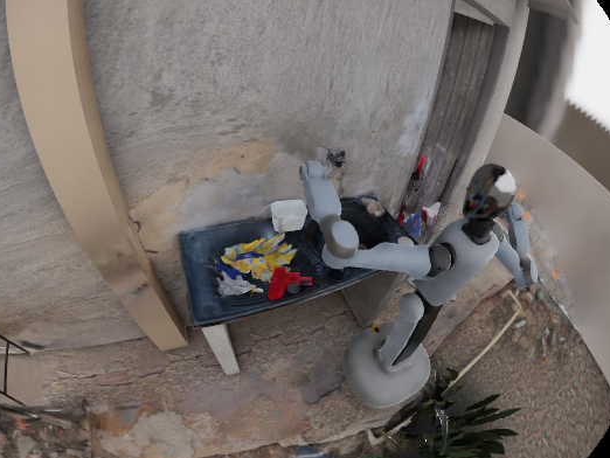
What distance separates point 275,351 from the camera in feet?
5.633

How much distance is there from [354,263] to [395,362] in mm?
990

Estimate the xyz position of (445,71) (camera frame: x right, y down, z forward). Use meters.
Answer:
(1.132, -1.218, 1.607)

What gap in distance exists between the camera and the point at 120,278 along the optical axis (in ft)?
3.303

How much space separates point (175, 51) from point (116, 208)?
61.4 cm

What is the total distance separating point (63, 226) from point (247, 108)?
3.282 feet

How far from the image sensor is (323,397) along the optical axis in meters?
1.485

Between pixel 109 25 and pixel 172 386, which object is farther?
pixel 172 386

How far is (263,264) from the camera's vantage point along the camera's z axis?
48.00 inches

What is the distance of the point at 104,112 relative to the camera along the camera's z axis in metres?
0.672

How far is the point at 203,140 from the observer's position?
948 millimetres

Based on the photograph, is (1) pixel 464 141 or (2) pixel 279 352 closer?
(2) pixel 279 352

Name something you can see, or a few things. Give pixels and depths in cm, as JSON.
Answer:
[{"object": "white plastic tub", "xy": [284, 213], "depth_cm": 138.0}, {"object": "yellow floral cloth", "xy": [261, 245], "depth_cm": 134.6}]

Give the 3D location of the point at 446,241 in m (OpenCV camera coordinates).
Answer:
(0.509, 0.046, 0.849)

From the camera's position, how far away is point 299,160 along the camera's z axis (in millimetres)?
1223

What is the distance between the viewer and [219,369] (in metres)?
1.557

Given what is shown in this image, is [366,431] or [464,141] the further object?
[464,141]

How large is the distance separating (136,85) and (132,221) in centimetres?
60.0
